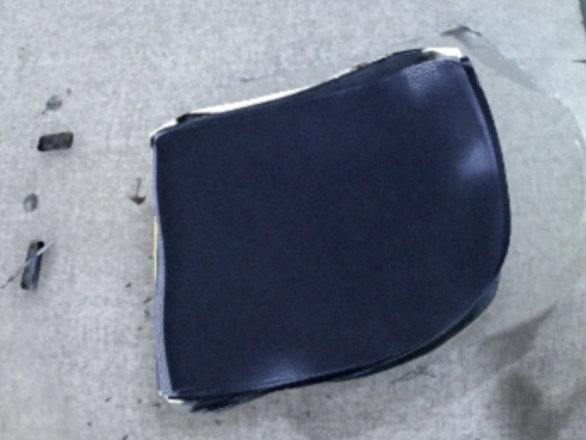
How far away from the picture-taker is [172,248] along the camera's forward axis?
0.212 metres

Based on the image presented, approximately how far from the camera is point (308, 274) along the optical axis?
205mm

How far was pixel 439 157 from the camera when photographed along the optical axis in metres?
0.210

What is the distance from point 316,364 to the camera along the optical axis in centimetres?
19.9

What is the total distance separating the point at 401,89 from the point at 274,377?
0.121m

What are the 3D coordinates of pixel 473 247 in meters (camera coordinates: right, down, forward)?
(0.066, 0.011, 0.200)

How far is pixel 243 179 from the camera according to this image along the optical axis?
21.6cm

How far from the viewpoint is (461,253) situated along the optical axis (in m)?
0.200

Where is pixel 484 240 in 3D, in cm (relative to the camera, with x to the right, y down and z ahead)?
(7.1, 0.8, 20.0)

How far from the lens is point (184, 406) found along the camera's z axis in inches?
8.80

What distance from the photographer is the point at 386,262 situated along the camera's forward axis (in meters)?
0.203

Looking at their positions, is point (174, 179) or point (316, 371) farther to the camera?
point (174, 179)

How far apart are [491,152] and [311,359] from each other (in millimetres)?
104

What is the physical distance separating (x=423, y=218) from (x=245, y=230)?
0.066 m

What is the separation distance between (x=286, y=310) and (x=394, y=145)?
7.5 cm

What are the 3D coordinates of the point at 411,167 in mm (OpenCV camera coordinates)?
(45, -20, 210)

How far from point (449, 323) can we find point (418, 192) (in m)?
0.050

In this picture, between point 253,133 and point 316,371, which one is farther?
point 253,133

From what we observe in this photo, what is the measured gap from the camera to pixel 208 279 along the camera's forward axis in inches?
8.19

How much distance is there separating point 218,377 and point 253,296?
3.3cm

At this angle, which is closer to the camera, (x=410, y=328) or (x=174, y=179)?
(x=410, y=328)
